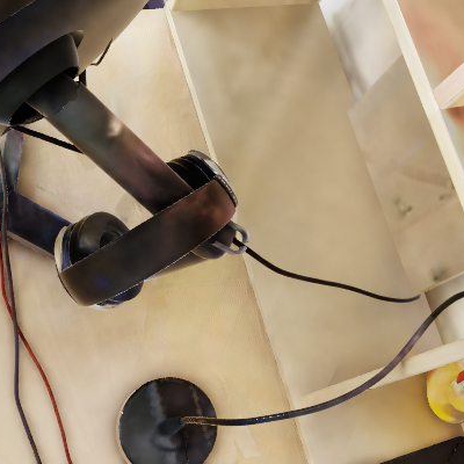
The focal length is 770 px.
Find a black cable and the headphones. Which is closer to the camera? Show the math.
Black cable: at (359, 290), depth ≈ 94.7 cm
Headphones: at (84, 267), depth ≈ 69.8 cm
Compare the depths: 69.8 < 94.7
Closer: headphones
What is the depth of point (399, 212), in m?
1.11
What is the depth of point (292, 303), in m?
1.04
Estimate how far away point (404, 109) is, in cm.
105.5
